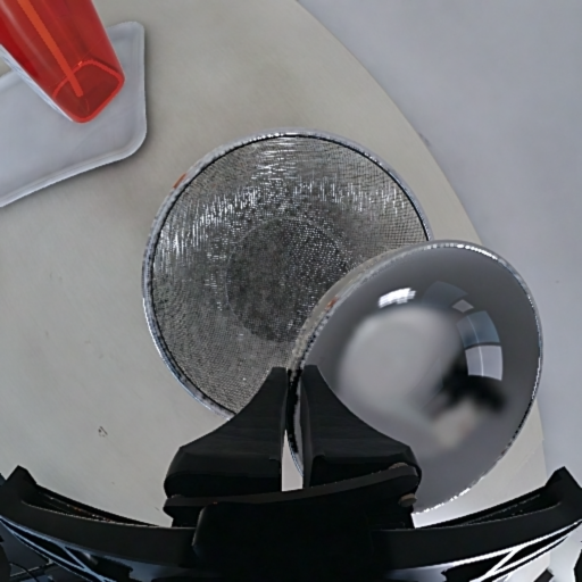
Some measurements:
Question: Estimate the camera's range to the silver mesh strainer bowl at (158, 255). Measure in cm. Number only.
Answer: 18.2

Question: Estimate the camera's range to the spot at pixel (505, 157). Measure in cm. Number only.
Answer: 21.4

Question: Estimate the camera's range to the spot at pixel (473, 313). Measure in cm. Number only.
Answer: 14.6

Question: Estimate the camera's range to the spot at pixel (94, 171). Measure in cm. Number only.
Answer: 23.0

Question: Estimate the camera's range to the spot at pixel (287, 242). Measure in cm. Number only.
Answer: 25.8

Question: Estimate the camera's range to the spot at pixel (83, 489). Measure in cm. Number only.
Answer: 23.8

